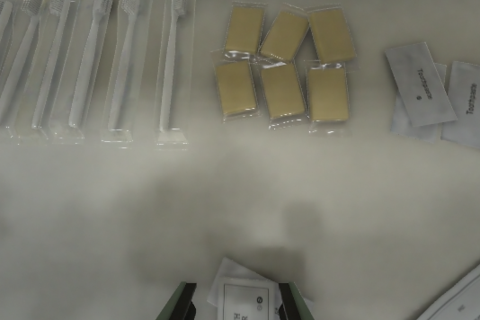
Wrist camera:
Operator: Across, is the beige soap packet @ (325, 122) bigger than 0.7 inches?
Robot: Yes
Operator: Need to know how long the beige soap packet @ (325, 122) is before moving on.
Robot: 2.7 inches
